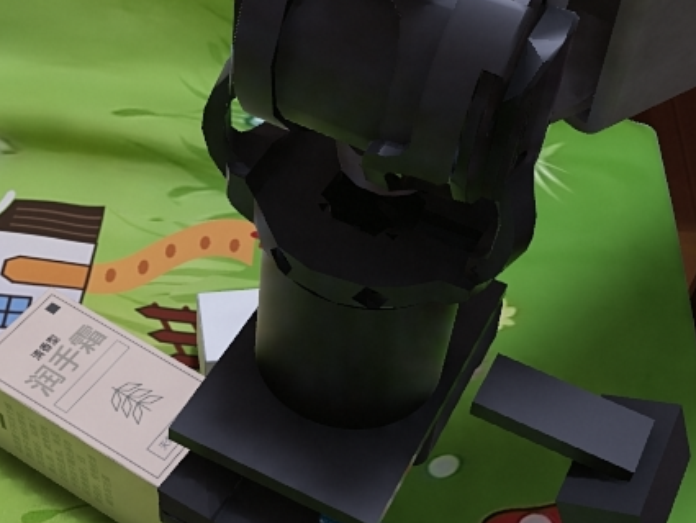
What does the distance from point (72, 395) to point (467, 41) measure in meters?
0.276

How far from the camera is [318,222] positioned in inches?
12.56

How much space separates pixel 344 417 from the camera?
351 millimetres

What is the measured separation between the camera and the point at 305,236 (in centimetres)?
31.5

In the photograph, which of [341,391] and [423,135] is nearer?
[423,135]

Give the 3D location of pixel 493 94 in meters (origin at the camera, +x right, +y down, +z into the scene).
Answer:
(0.030, -0.034, 0.256)

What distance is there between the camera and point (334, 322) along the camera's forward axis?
1.057 feet

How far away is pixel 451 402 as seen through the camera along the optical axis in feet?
1.297

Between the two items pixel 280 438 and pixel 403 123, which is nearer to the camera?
pixel 403 123

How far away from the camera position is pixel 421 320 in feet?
1.069

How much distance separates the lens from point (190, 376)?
0.484 metres

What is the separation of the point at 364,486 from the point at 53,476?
0.664 ft

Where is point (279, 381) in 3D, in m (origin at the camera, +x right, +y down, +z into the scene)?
(-0.020, 0.034, 0.354)

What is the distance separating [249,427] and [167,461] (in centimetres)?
11.5

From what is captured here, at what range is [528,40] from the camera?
0.863 feet

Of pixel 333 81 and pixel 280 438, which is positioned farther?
pixel 280 438

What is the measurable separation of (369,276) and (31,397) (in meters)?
0.213

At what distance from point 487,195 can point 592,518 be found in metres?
0.109

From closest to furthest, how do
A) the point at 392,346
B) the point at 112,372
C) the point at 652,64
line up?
1. the point at 652,64
2. the point at 392,346
3. the point at 112,372

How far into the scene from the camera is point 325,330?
32.6 cm

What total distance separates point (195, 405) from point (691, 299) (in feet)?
2.732

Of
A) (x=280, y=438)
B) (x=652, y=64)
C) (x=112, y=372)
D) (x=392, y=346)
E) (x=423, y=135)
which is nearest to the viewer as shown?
(x=423, y=135)

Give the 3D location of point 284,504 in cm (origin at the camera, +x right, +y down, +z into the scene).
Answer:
(-1.9, 7.1, 36.2)
